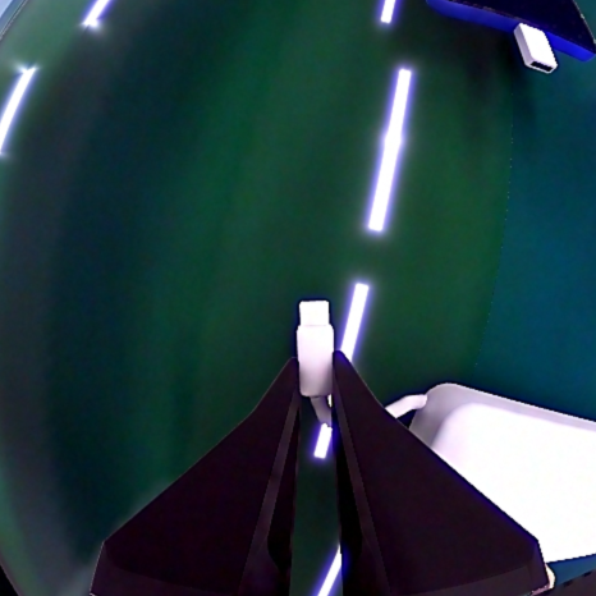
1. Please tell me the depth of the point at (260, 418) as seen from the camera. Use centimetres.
Looking through the camera, the point at (260, 418) is about 6.0 cm away.
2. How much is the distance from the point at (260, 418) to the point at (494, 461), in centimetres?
The vector from the point at (260, 418) to the point at (494, 461) has a length of 7.8 cm.
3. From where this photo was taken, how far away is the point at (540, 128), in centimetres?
Along the camera's viewing axis, the point at (540, 128) is 10.2 cm out.
